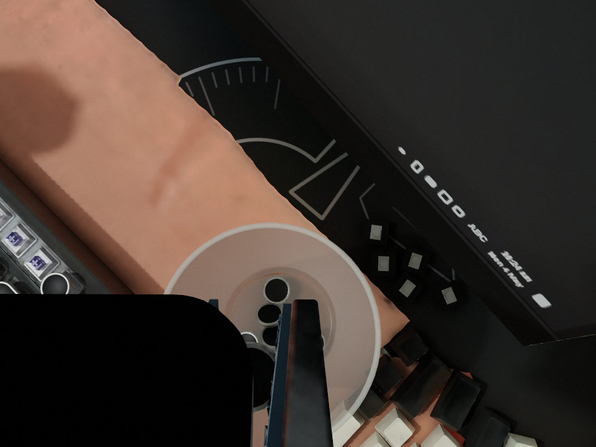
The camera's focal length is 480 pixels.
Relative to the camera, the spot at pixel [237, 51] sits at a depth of 325 mm.
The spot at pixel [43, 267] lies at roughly 274 mm from the camera.
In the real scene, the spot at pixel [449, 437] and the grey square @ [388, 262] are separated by 106 mm, point to point.
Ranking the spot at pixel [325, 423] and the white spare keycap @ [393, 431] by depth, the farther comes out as the white spare keycap @ [393, 431].
